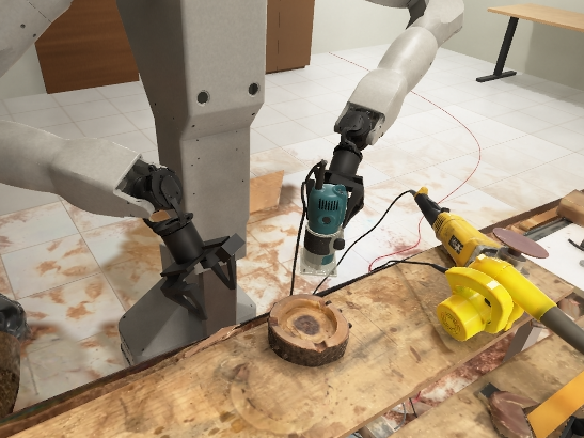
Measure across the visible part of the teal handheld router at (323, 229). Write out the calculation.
Real span ≈ 19.2 cm
Opposite edges: (320, 276), (327, 183)
Apparent span = sqrt((327 - 320)^2 + (276 - 183)^2) = 93 px
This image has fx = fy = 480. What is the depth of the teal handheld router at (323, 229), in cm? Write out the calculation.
Distance from the camera = focal length * real span / apparent span = 480 * 19.2 / 93 = 99.1 cm
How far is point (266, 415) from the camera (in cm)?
80.5
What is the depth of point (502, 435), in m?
0.791
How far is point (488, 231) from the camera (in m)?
1.350
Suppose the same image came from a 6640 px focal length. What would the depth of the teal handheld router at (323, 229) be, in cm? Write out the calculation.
Distance from the camera = focal length * real span / apparent span = 6640 * 19.2 / 93 = 1370.8 cm
